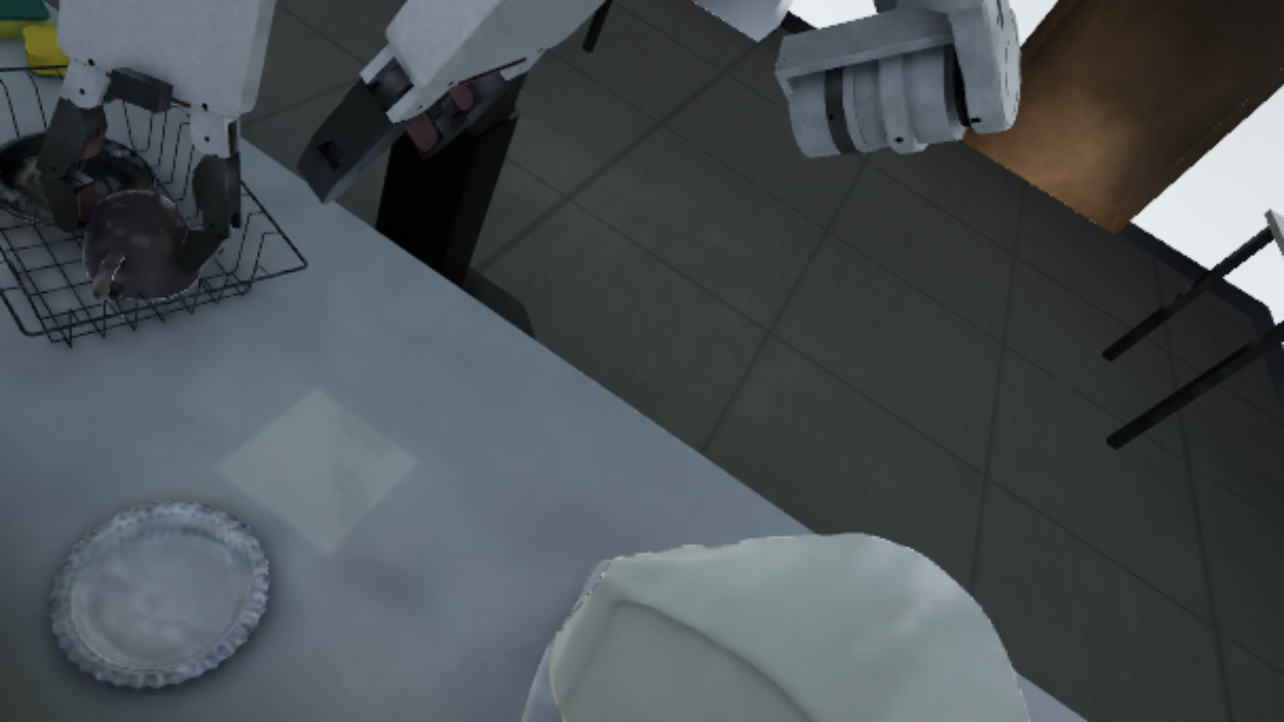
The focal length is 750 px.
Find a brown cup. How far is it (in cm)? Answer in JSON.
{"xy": [142, 233], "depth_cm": 70.4}
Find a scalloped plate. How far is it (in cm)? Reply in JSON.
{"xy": [191, 564], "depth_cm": 62.7}
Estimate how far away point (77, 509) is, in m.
0.629
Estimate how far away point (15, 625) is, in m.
0.562
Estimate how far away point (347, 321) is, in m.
0.855
